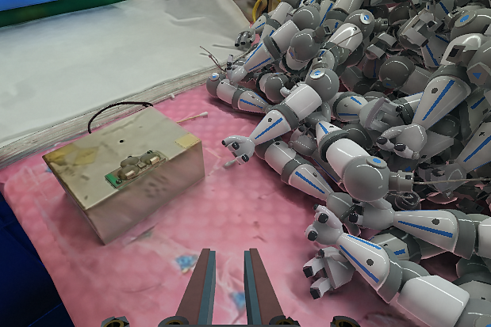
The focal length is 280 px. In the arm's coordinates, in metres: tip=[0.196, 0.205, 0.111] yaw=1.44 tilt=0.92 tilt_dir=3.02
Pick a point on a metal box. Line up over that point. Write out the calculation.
Metal box: pixel (156, 150)
Spot straight below the gripper: (230, 317)
Offset right in the picture ≈ -0.071 m
Offset up in the picture ≈ 0.133 m
Picture right, in the arm's axes = (cos(yaw), sin(yaw)) = (cos(1.44), sin(1.44)) = (0.130, 0.991)
Picture up, in the arm's axes = (-sin(yaw), cos(yaw)) = (-0.991, 0.130)
Move = offset right * picture right + offset up * picture up = -0.071 * (0.130, 0.991) + 0.133 * (-0.991, 0.130) = (-0.141, -0.053) m
Goal = tip + move = (0.196, 0.205) + (-0.141, -0.053) = (0.055, 0.152) m
Length of the move = sqrt((-0.141)^2 + (-0.053)^2) = 0.151 m
Already lined up (within 0.02 m)? 0.151 >= 0.02, so no
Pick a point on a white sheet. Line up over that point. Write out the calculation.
White sheet: pixel (71, 129)
Spot straight below the gripper: (230, 317)
Offset right in the picture ≈ -0.214 m
Offset up in the picture ≈ 0.230 m
Picture right, in the arm's axes = (cos(yaw), sin(yaw)) = (cos(1.44), sin(1.44)) = (0.130, 0.991)
Picture up, in the arm's axes = (-sin(yaw), cos(yaw)) = (-0.991, 0.130)
Move = offset right * picture right + offset up * picture up = -0.214 * (0.130, 0.991) + 0.230 * (-0.991, 0.130) = (-0.256, -0.182) m
Goal = tip + move = (0.196, 0.205) + (-0.256, -0.182) = (-0.060, 0.023) m
Length of the move = sqrt((-0.256)^2 + (-0.182)^2) = 0.314 m
Already lined up (within 0.02 m)? 0.314 >= 0.02, so no
